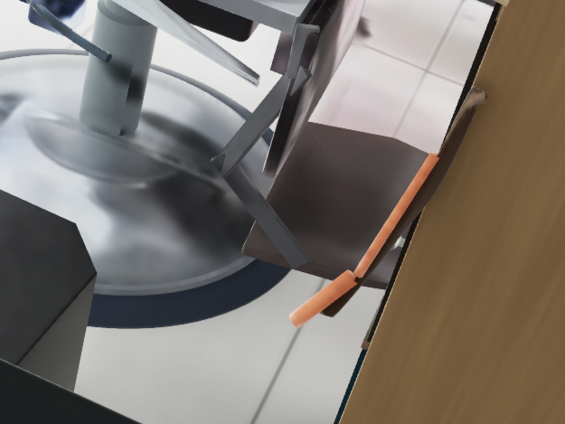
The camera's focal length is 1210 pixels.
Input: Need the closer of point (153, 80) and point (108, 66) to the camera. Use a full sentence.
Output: Between point (108, 66) and point (153, 80), the nearer to the camera turns out to be point (108, 66).
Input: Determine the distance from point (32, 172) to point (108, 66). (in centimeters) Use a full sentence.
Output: The Euclidean distance from point (32, 172) to point (108, 66) measures 19 centimeters.
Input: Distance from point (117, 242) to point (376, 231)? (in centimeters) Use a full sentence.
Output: Between point (376, 231) and point (117, 242), the distance is 37 centimeters.
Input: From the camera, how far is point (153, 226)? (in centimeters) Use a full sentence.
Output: The depth at point (153, 226) is 176 centimeters.
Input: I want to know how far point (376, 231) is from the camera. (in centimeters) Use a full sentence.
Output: Point (376, 231) is at a depth of 174 centimeters.
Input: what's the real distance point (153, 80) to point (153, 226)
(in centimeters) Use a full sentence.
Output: From point (153, 80) to point (153, 226) it is 37 centimeters.
